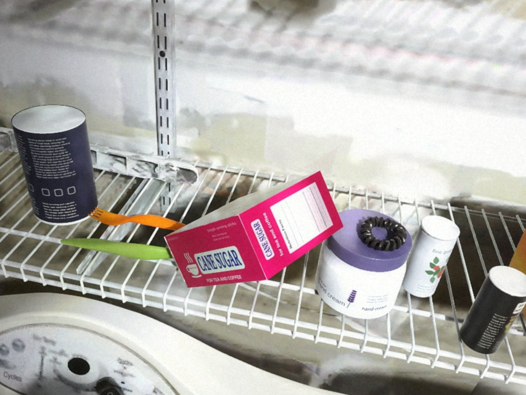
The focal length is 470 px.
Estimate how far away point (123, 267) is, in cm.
100.0
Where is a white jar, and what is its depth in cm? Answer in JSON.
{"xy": [367, 292], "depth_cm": 49.4}
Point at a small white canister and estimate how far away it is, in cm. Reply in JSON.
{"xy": [439, 239], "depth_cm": 50.9}
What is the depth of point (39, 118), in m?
0.565
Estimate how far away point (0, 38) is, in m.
0.754
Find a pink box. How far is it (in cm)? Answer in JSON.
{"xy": [227, 240], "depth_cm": 44.5}
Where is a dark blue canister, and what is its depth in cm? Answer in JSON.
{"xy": [66, 165], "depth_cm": 56.6}
